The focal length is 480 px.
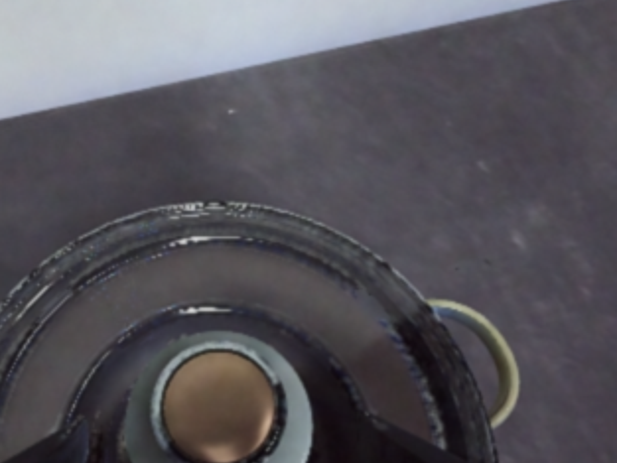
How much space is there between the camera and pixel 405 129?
504 millimetres

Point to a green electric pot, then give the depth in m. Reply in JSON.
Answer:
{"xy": [509, 387], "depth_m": 0.247}

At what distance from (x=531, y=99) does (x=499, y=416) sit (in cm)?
40.3

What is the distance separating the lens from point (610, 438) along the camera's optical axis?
0.37 m

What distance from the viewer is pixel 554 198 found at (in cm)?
48.5

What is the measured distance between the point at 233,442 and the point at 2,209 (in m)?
0.35

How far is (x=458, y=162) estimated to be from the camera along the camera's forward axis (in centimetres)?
49.1

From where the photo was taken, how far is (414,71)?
55.1cm

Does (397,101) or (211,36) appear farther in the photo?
(397,101)

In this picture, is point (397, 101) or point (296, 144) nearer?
point (296, 144)

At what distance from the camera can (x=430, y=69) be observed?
1.825 feet

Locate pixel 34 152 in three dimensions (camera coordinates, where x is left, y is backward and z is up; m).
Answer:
(0.261, -0.417, 0.074)

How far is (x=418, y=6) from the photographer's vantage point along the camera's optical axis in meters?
0.56

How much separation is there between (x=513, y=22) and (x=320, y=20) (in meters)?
0.24

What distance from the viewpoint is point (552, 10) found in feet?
2.10

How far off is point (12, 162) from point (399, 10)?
0.42 metres

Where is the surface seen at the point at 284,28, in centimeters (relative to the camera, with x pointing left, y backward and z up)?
(3.3, -50.7, 20.1)

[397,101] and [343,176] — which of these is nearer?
[343,176]
